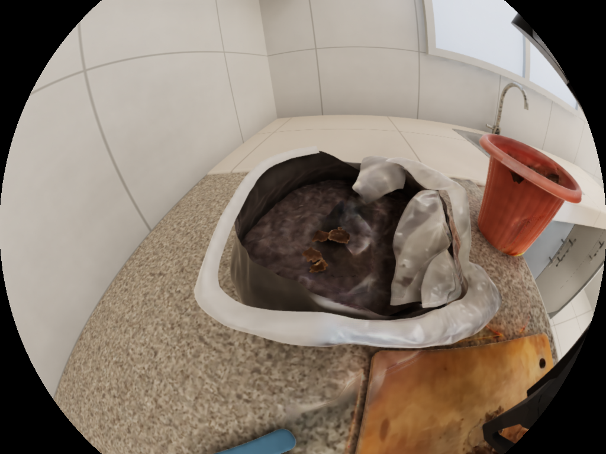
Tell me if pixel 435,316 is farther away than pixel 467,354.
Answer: no
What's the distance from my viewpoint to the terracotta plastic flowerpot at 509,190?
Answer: Estimated at 15.5cm.
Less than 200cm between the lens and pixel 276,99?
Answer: yes
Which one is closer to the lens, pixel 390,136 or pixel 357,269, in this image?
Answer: Going with pixel 357,269.
